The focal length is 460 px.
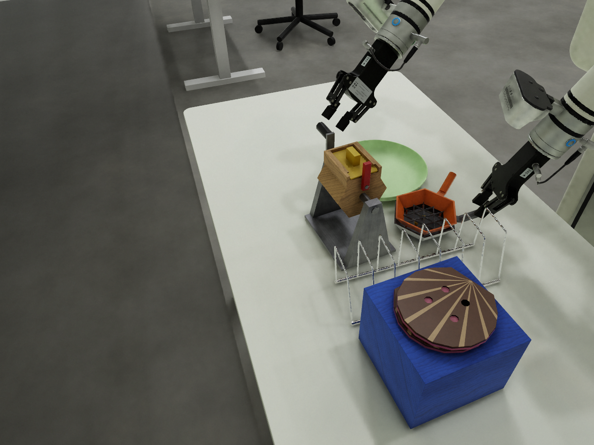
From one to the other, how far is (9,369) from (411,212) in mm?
1386

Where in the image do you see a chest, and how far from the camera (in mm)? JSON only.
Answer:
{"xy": [442, 383], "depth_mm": 503}

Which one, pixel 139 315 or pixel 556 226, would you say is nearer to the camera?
pixel 556 226

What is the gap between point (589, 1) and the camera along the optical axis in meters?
0.722

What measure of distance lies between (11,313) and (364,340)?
4.888 feet

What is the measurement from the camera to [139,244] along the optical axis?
185.8 cm

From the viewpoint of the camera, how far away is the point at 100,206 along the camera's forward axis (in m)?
2.036

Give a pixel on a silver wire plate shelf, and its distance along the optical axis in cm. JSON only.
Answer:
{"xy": [498, 280], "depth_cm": 72.3}

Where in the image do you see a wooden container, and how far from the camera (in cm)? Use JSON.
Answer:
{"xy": [332, 210], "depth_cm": 84.9}

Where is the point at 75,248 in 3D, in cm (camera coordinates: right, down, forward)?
(-89.5, 10.4, 185.2)

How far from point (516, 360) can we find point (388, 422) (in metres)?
0.172

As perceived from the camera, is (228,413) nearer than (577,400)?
No

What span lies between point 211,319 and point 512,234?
3.525 feet

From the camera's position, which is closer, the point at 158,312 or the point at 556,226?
the point at 556,226

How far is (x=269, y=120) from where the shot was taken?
1.105 m

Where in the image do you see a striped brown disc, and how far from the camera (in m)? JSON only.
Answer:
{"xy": [478, 319], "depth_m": 0.525}

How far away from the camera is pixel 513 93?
0.620 meters

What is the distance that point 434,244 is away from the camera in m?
0.791

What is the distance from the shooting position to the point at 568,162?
68.9cm

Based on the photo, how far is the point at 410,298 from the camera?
55.0cm

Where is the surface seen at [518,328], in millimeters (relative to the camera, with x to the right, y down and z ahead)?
(256, 123, 531)

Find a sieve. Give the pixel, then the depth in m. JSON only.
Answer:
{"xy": [420, 194], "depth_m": 0.841}
